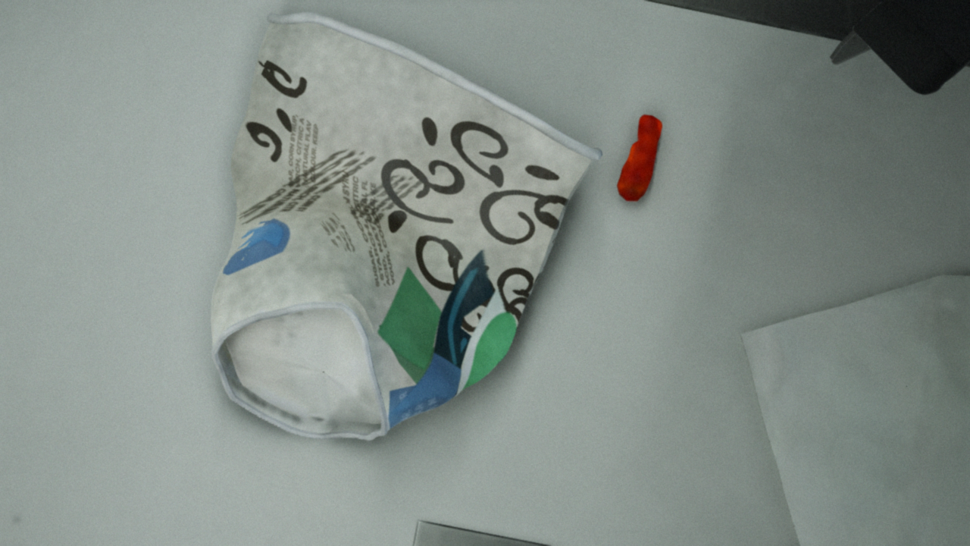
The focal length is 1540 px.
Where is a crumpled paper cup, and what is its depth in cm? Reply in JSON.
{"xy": [460, 207], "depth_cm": 44.8}
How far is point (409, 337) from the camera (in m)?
0.428
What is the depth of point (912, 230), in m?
0.499
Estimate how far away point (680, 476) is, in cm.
47.2
